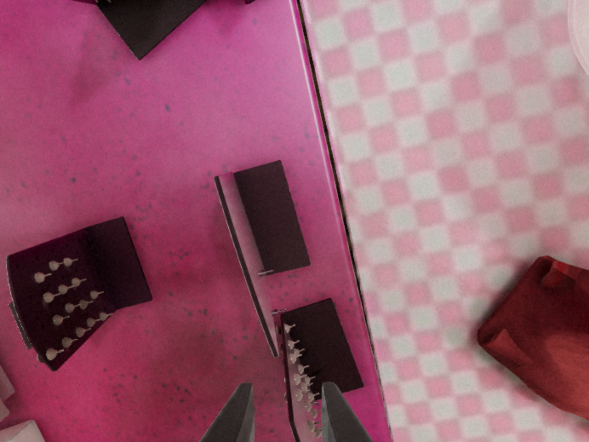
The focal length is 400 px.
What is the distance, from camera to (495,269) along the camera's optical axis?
219 millimetres

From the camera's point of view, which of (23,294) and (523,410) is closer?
(23,294)

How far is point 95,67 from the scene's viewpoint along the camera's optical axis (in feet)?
0.714

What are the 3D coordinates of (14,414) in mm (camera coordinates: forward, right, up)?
(268, -188, -129)

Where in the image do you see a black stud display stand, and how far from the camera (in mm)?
[311,339], 234 mm

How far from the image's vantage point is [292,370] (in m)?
0.186

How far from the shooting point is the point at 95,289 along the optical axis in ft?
0.740

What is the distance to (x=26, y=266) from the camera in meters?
0.172

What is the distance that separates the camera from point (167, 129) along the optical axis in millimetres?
221

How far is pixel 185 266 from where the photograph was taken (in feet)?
0.773

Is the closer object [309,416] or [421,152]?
[309,416]

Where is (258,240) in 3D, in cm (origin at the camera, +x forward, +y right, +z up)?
(22.5, -2.0, -1.1)

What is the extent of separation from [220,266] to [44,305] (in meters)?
0.089

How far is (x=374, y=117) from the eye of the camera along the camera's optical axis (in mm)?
209

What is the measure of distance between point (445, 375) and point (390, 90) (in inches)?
6.41

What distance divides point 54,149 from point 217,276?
0.119 metres

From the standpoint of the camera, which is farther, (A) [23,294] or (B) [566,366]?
(B) [566,366]

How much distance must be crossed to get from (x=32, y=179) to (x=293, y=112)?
0.158 metres
